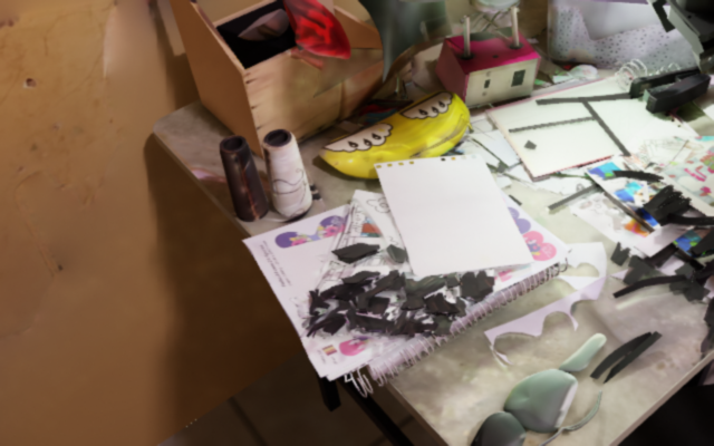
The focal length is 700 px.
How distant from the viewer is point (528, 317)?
749 mm

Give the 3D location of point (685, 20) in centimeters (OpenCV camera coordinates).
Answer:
(37.7, -23.2, 80.3)

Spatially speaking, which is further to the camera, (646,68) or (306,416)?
(306,416)

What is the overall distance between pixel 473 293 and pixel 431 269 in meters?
0.056

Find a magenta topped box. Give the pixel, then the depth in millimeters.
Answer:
(497,59), 984 millimeters

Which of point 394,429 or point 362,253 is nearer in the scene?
point 362,253

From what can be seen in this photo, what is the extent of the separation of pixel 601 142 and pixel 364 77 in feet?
1.125

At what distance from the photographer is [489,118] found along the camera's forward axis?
1.001 m

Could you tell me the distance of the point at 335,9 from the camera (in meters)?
1.153

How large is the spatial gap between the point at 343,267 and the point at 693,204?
16.22 inches

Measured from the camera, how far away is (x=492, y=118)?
0.989 metres

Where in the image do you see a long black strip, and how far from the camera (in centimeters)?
(594, 112), 97.0 centimeters

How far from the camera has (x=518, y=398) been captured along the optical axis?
670 millimetres

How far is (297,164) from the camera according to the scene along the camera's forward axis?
85.5cm

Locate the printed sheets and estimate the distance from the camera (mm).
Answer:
[289,268], 801 mm

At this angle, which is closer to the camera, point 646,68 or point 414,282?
point 414,282

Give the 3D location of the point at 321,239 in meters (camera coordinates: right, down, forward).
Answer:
(-0.042, 0.019, 0.833)

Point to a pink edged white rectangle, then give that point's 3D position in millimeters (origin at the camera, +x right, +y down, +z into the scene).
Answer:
(548, 153), at (252, -92, 924)

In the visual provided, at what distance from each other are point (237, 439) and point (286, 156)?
0.954 m

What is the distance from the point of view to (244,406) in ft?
5.376

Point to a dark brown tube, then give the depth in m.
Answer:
(235, 147), 0.860 m

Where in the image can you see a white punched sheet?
(460, 213)

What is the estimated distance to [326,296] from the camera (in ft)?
2.468
